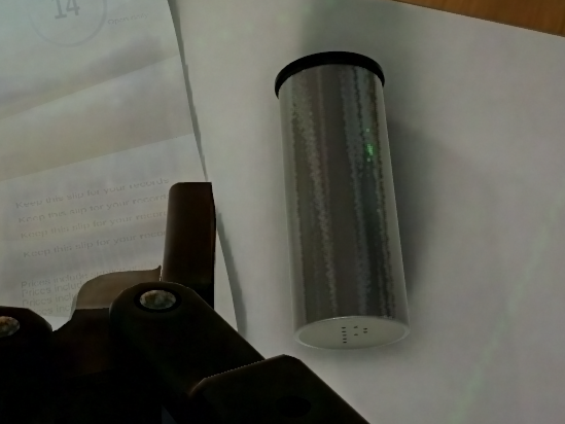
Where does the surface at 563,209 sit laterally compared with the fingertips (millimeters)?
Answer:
Right: 75 millimeters.
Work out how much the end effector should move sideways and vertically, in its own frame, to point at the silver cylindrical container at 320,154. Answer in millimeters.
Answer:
Right: 1 millimeter; down: 32 millimeters.
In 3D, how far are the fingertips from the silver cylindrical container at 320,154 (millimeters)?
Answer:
Approximately 112 millimeters.
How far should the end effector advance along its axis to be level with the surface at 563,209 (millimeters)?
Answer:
Approximately 115 millimeters.
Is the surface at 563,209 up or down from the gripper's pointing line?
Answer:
It's down in the gripper's frame.
